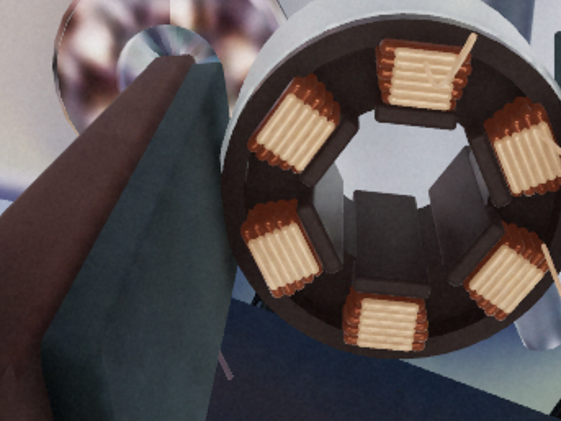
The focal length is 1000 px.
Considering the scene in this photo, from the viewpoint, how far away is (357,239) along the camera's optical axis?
0.344 ft

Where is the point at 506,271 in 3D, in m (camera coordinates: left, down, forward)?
(-0.022, 0.006, 0.094)

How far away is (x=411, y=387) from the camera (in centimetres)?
85.8

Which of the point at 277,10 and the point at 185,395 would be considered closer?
the point at 185,395

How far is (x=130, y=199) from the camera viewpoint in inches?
2.73

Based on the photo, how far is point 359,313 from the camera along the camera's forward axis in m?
0.098

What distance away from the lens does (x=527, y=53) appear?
3.60 inches

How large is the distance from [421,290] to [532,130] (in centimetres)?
1.9

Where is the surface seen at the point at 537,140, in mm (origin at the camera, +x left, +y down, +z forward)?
(-23, -6, 89)

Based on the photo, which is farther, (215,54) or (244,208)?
(215,54)

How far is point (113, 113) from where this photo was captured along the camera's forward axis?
0.285 ft

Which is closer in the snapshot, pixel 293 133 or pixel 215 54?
pixel 293 133

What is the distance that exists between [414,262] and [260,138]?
0.022 metres

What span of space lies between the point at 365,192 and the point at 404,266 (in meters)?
0.020

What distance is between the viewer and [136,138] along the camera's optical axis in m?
0.080

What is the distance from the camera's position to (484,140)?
90 millimetres

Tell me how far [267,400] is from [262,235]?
0.677 meters
